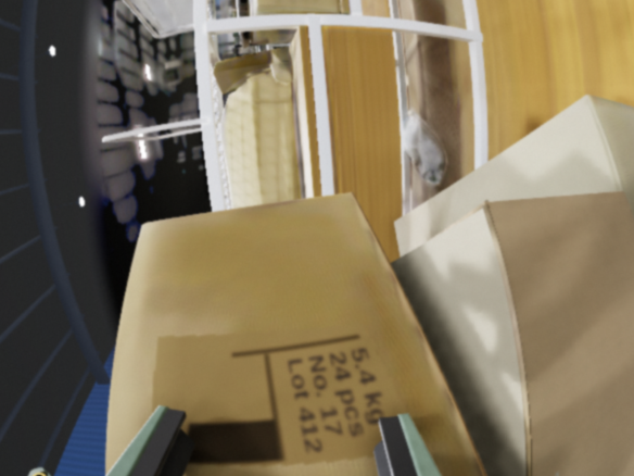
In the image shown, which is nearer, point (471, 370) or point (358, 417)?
point (358, 417)

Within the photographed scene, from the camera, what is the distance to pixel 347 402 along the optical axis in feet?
0.43

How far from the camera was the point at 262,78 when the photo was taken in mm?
682

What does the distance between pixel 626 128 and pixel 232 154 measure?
0.81 metres

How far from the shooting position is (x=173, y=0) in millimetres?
647

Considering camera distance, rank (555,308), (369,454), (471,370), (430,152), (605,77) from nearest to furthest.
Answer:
(369,454), (555,308), (471,370), (605,77), (430,152)

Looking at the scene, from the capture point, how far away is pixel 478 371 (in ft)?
0.52

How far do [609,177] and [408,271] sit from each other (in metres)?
0.20

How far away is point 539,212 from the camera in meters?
0.15

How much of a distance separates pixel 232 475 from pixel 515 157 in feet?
1.26

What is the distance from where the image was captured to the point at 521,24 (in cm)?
47.7

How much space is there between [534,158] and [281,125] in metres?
0.54

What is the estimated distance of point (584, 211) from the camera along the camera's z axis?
15.9 centimetres

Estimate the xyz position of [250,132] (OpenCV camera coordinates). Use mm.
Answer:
(-159, -252, 733)

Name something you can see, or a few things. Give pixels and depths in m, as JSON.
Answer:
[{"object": "plastic packaging", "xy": [418, 135], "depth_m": 0.976}]

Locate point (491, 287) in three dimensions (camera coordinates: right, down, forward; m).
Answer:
(0.088, 0.025, 0.147)

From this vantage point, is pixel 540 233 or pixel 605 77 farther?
pixel 605 77

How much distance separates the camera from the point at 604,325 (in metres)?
0.14
